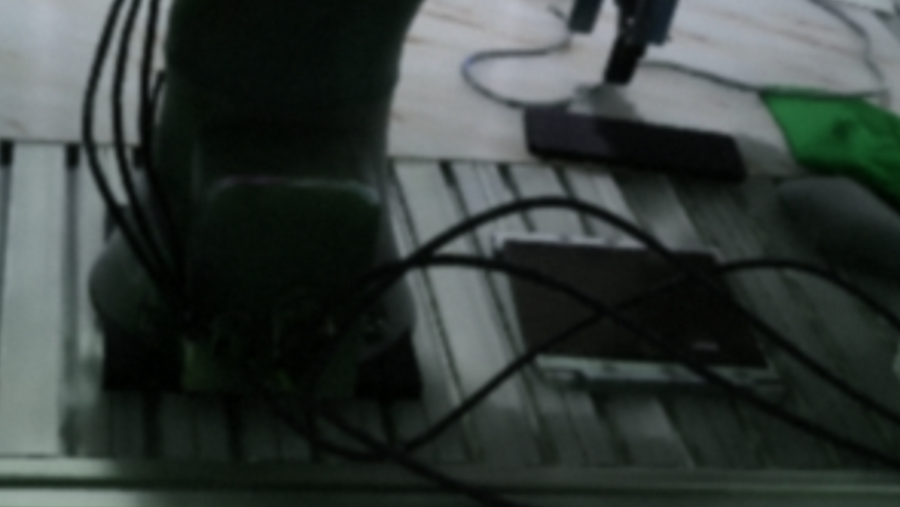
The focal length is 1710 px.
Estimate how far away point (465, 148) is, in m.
1.290
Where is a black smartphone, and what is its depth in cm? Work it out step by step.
Location: (672, 142)
Endpoints: (525, 130), (743, 160)
Size in pixels = √((743 - 525)² + (160 - 130)²) = 220 px
Real size ≈ 17.3 cm
Depth = focal length · real size / size in pixels = 1710 · 17.3 / 220 = 134.5 cm
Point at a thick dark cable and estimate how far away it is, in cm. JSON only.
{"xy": [788, 416], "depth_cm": 100.6}
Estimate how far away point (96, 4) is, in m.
1.398
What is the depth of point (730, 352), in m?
1.091
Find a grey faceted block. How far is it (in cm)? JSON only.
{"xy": [886, 242], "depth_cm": 123.7}
